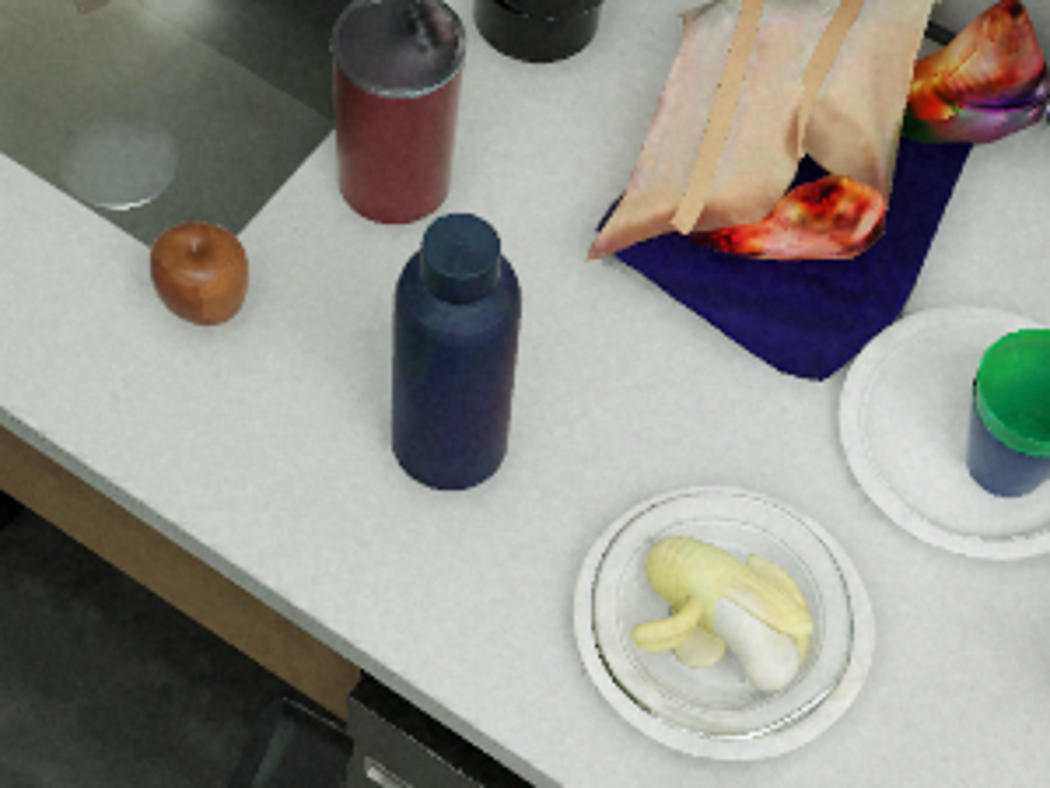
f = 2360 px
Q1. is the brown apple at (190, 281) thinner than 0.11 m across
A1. Yes.

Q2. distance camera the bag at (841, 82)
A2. About 1.6 m.

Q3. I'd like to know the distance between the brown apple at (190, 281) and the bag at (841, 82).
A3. About 0.4 m.

